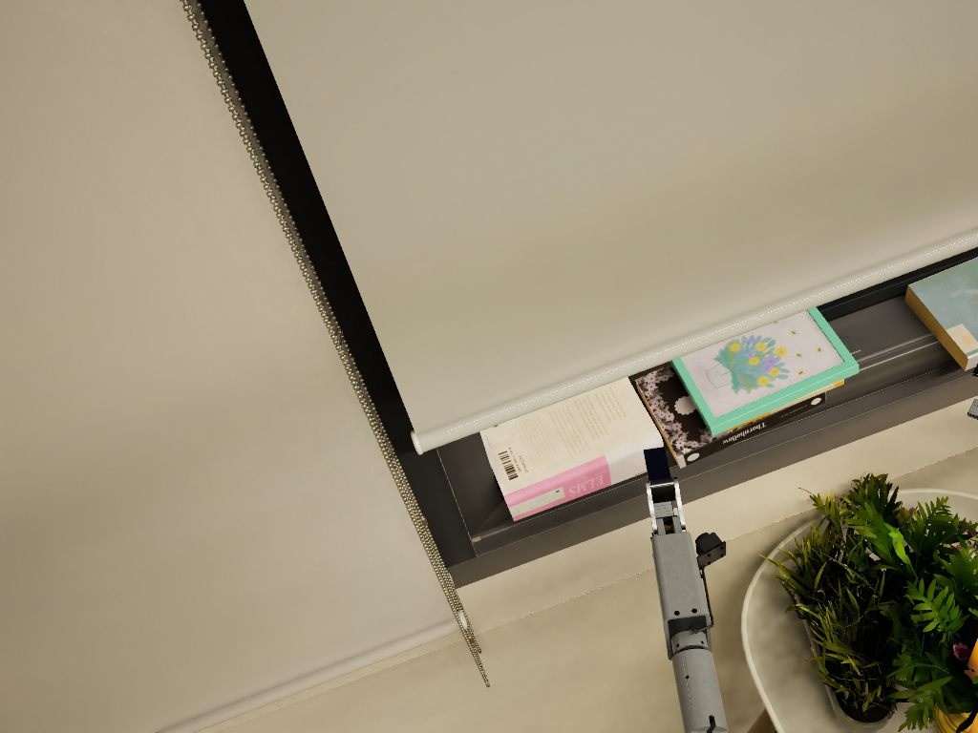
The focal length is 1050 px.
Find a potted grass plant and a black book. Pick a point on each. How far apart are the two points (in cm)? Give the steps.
Potted grass plant: at (814, 587), depth ≈ 125.0 cm
Black book: at (671, 409), depth ≈ 130.0 cm
Gap in the image plane ≈ 26.4 cm
Depth gap = 130.0 - 125.0 = 5.0 cm
Total distance = sqrt(gap in the image plane^2 + depth gap^2) = sqrt(26.4^2 + 5.0^2) = 26.9 cm
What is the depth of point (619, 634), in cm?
142.5
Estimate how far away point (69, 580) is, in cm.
93.4
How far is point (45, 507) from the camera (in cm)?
85.8
